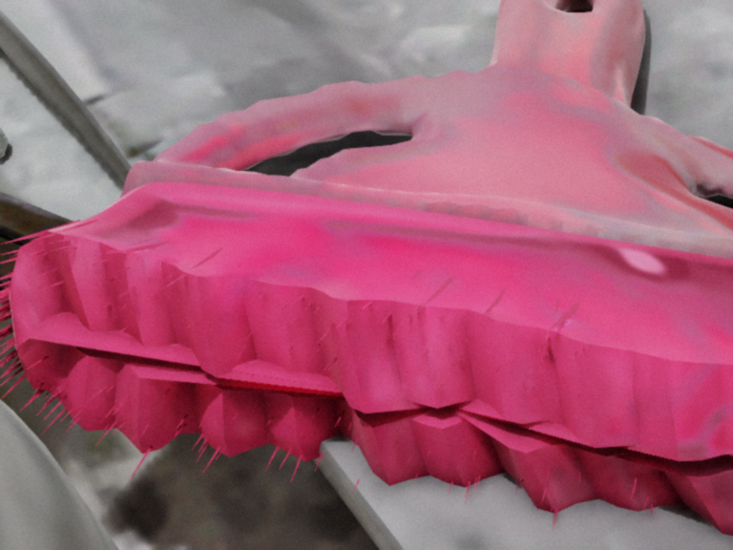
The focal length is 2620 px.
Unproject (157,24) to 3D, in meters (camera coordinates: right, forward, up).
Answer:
(-0.049, 0.617, 0.059)

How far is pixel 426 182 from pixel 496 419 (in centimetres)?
8.2

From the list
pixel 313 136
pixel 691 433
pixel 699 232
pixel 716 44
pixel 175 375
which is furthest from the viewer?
pixel 716 44

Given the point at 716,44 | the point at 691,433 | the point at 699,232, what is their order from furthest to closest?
the point at 716,44 > the point at 699,232 > the point at 691,433

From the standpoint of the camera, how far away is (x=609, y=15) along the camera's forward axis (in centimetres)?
59.8

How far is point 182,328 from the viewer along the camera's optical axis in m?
0.494

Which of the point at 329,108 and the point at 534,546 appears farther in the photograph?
the point at 329,108

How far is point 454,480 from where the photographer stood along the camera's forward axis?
1.569ft

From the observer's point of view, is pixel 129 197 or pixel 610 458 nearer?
pixel 610 458

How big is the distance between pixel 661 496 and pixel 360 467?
56 millimetres

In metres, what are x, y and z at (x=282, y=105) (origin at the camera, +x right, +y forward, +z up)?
(-0.018, 0.562, 0.036)

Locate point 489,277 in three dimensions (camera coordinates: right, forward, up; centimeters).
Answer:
(2.3, 49.5, 0.0)

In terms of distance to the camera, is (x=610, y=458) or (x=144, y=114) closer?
(x=610, y=458)

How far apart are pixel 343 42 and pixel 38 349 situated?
152mm

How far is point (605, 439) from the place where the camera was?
1.521 ft

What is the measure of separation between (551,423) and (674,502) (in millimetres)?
27

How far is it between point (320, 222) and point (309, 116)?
0.050 m

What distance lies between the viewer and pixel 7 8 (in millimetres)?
628

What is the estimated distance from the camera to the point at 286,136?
0.556 meters

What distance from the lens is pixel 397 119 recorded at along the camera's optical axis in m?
0.566

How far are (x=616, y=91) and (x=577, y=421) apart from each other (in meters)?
0.131

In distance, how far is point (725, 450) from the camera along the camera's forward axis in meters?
0.465

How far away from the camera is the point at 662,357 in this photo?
46.3 centimetres
